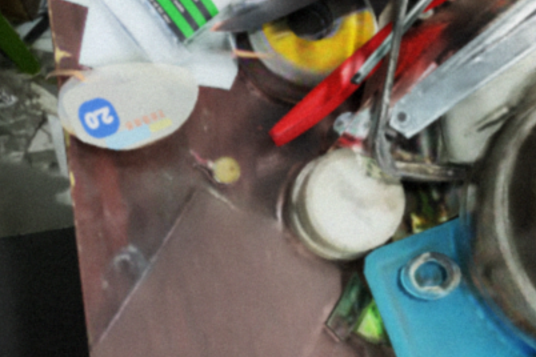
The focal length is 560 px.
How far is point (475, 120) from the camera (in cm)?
21.1
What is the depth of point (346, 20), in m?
0.221
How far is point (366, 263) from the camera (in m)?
0.202
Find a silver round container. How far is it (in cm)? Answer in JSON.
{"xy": [347, 205], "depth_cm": 20.0}
